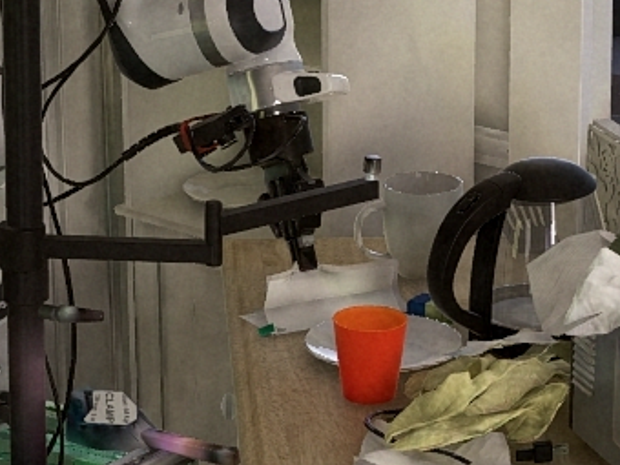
| real distance the orange cup near (x=371, y=360) to the green dish cloth near (x=511, y=387) | 0.2 meters |
| the spot at pixel (x=345, y=84) depth estimate | 3.1 meters |
| 3D distance between the spot at pixel (x=365, y=225) and the spot at pixel (x=440, y=289) | 0.6 meters |
| the green dish cloth near (x=511, y=387) distance from viewpoint | 2.8 meters |
| depth to the orange cup near (x=371, y=360) | 2.9 meters |
